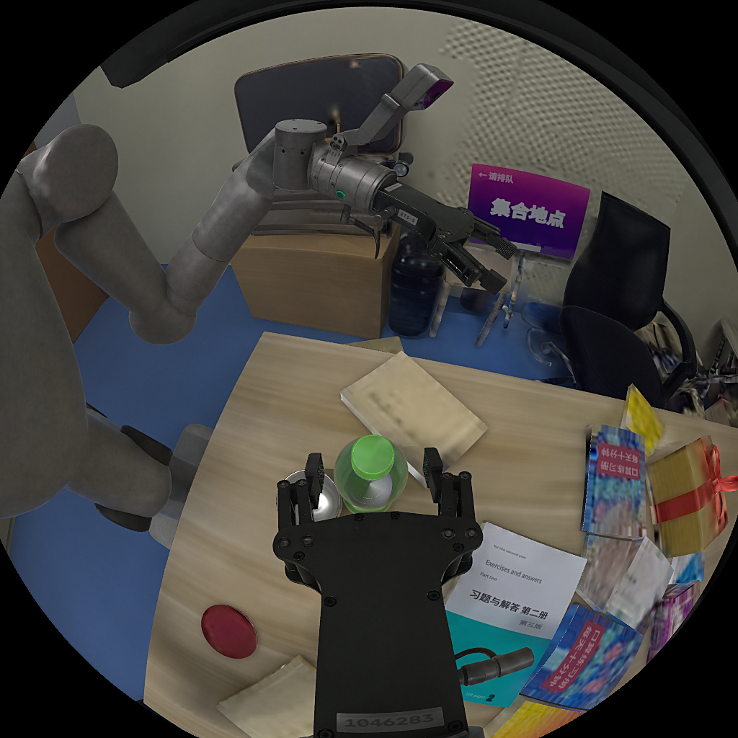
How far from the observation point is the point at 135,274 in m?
0.263

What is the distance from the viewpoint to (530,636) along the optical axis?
0.206 metres

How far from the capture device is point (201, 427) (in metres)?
0.870

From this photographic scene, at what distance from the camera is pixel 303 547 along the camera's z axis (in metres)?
0.098

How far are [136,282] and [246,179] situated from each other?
19.8 centimetres

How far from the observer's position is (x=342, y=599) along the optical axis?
7.6 cm

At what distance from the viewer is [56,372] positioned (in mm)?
138

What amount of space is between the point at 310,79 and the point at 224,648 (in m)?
1.343

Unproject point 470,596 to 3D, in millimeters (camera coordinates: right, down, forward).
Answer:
(129, 289, 257)

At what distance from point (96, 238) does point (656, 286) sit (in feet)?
5.645

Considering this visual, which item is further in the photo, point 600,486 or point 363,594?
point 600,486

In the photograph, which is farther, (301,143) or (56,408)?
(301,143)

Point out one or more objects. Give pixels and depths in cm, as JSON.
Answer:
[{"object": "blue paperback book", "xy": [620, 501], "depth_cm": 29.6}, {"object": "gift box", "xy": [660, 478], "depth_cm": 28.4}, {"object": "brownish-grey booklet", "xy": [602, 566], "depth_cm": 24.5}, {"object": "white booklet", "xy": [636, 539], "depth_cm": 25.6}, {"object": "blue booklet", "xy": [571, 612], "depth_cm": 21.8}, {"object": "office chair", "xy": [602, 321], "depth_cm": 91.5}]

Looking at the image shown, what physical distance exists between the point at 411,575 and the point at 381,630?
2.5 cm

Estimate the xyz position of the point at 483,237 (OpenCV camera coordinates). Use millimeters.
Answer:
(126, -146, 269)

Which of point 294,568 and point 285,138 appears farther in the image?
point 285,138

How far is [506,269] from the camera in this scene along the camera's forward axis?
1204 mm

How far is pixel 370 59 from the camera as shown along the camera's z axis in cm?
45.8
